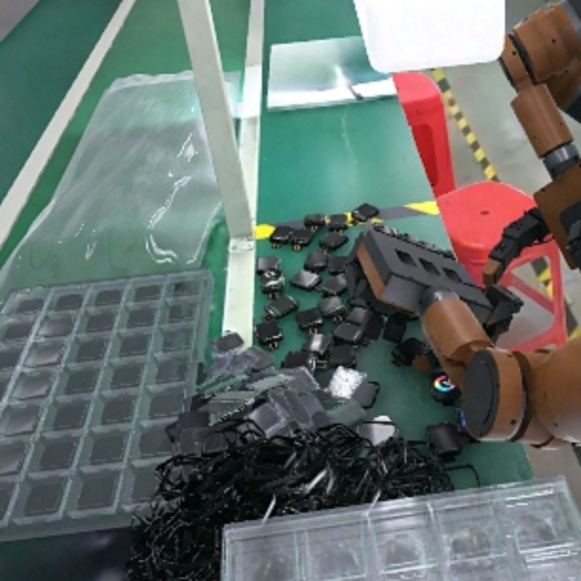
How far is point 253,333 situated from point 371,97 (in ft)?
2.60

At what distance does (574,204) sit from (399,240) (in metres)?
0.26

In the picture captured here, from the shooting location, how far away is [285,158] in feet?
4.76

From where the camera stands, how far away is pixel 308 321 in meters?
1.00

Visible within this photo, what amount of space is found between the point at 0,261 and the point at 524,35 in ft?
2.89

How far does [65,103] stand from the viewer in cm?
183.3

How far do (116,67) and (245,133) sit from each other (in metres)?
0.64

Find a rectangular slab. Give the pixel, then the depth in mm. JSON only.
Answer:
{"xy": [321, 63], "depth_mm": 1821}

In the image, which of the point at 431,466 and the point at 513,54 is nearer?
the point at 431,466

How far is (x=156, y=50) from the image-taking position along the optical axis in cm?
210.8

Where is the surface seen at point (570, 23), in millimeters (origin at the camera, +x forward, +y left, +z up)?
(921, -350, 334)

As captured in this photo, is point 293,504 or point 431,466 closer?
point 293,504

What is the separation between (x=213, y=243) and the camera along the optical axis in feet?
4.06

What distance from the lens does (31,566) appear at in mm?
777

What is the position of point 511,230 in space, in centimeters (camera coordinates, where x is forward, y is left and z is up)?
(100.0, -30.0, 8.1)

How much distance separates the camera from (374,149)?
1.44m

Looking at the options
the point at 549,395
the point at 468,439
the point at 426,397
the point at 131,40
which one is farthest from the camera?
the point at 131,40

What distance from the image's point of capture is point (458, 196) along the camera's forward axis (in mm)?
1827

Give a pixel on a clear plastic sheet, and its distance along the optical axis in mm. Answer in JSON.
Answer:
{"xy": [109, 251], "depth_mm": 1175}
